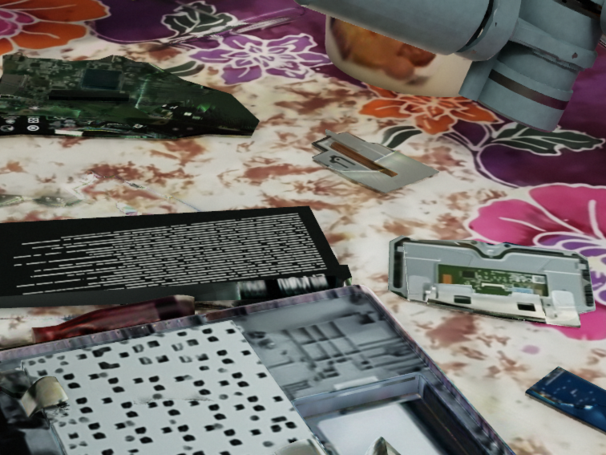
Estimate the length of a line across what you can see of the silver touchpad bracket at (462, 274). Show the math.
Physical size ≈ 12.1 cm
Edge pixels: (388, 265), (593, 291)
Apparent size = √((593 - 388)² + (291 - 265)²) = 207 px
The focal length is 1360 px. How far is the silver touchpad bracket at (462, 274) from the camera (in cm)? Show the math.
Depth = focal length × physical size / apparent size = 1360 × 12.1 / 207 = 79.5 cm
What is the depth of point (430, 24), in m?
0.80
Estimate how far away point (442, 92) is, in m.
1.01
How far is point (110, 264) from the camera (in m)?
0.76
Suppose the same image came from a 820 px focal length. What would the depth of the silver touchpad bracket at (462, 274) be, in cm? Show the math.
Depth = focal length × physical size / apparent size = 820 × 12.1 / 207 = 47.9 cm
